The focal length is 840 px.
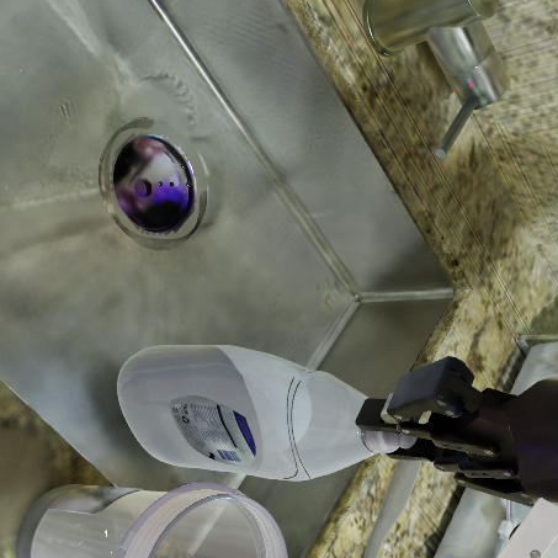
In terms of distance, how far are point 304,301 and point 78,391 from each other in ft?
0.929

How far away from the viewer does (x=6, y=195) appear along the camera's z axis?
2.273 feet

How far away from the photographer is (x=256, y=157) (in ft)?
2.857

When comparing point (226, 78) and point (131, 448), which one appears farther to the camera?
point (226, 78)

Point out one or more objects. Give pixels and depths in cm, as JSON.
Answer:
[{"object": "clear dish soap bottle", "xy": [292, 439], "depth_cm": 57.5}]

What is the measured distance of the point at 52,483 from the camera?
52.9 cm

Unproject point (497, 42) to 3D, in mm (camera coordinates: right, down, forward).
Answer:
(200, -213, 787)

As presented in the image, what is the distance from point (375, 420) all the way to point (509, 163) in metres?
0.438

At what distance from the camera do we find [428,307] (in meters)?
0.873

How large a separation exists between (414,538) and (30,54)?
0.540 m

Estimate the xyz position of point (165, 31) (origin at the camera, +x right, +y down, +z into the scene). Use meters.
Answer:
(-0.102, -0.223, 0.805)

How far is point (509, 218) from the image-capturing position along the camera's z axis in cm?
90.6

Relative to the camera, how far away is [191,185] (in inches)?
32.55

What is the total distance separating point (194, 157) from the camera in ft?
2.702

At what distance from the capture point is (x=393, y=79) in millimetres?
783

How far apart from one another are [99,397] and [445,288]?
368 mm

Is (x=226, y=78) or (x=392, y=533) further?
(x=226, y=78)
